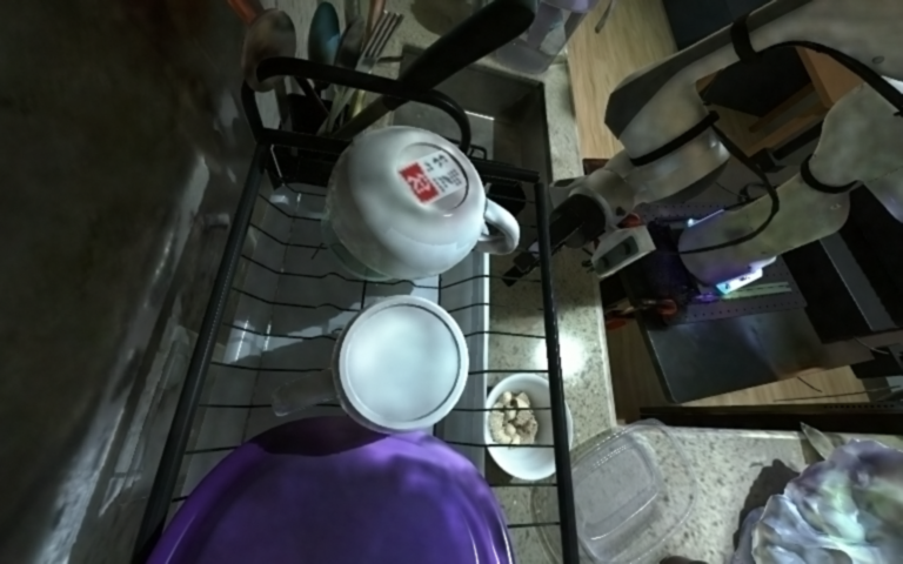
the white mug at pixel (420,192) camera distance: 0.206 m
the white mug at pixel (420,192) width: 0.099 m
3D distance between the utensil at pixel (355,28) and the white mug at pixel (420,192): 0.119 m
